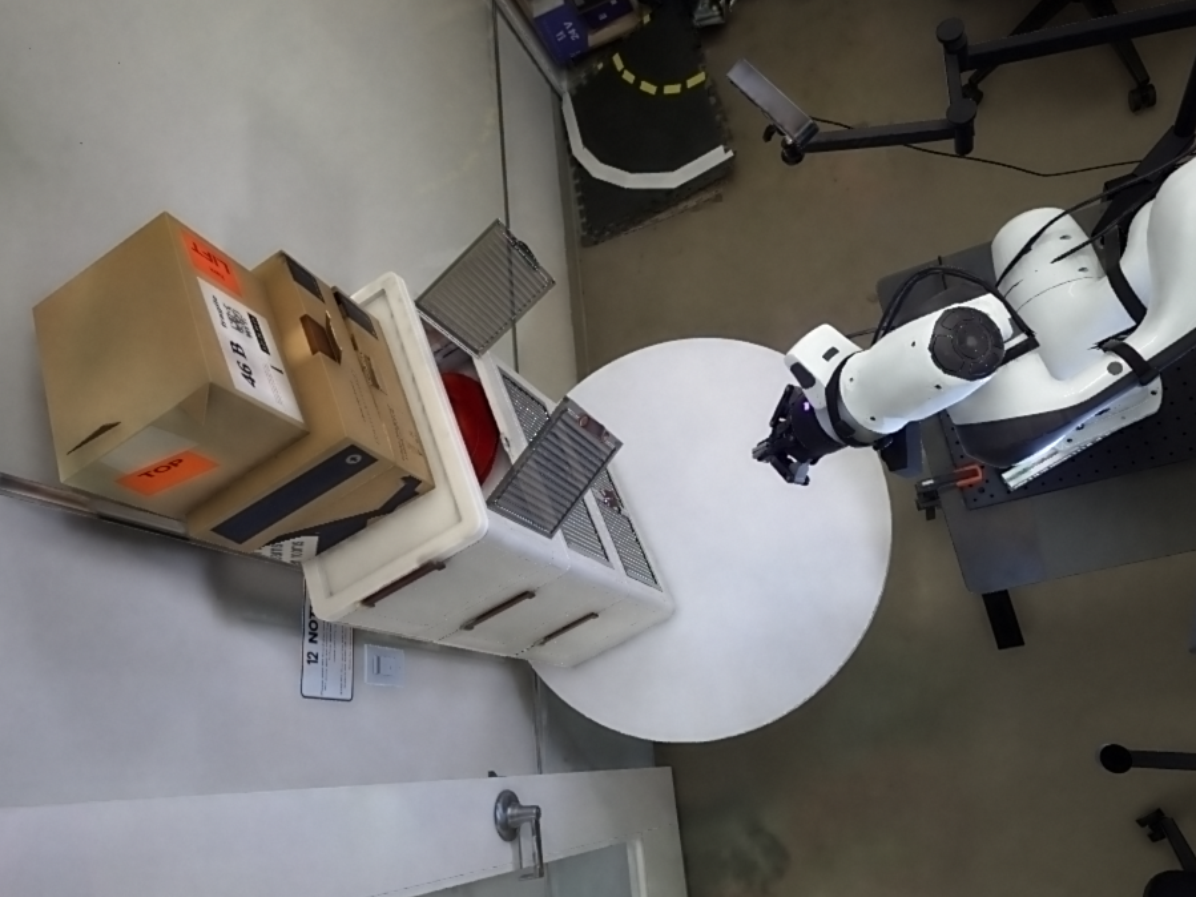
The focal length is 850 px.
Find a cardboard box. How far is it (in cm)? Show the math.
Pixel: (156, 353)
Opposite edges: (87, 266), (228, 485)
Size in pixels = sqrt((228 - 87)**2 + (485 - 266)**2) = 260 px
Physical size ~ 30.2 cm
Depth = focal length * physical size / size in pixels = 850 * 30.2 / 260 = 98.7 cm
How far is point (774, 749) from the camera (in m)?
2.37
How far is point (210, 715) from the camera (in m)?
1.21
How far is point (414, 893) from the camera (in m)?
1.32
